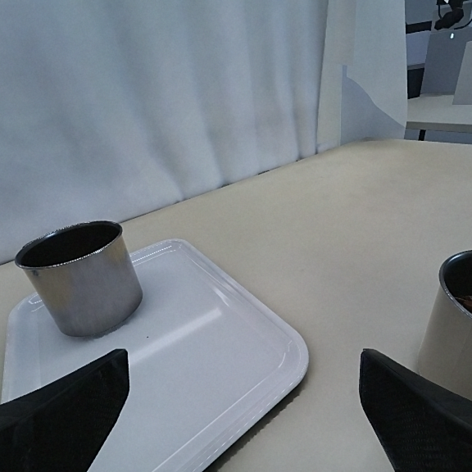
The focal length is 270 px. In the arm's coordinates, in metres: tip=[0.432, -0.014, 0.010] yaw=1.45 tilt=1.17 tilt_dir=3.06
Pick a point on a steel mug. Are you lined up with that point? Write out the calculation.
Steel mug: at (95, 262)
Going straight down, the gripper lands at: (261, 454)
Error right in the image ~ -0.125 m
Error up in the image ~ 0.107 m
Image right, in the arm's axes = (cos(yaw), sin(yaw)) = (cos(1.45), sin(1.45)) = (0.121, 0.993)
Image up, in the arm's axes = (-sin(yaw), cos(yaw)) = (-0.993, 0.121)
Move = error right * image right + error up * image up = -0.125 * (0.121, 0.993) + 0.107 * (-0.993, 0.121) = (-0.121, -0.111) m
New position = tip + move = (0.432, -0.014) + (-0.121, -0.111) = (0.311, -0.125) m
Distance to move = sqrt((-0.121)**2 + (-0.111)**2) = 0.164 m
Lined up (within 0.02 m)? 0.164 >= 0.02, so no
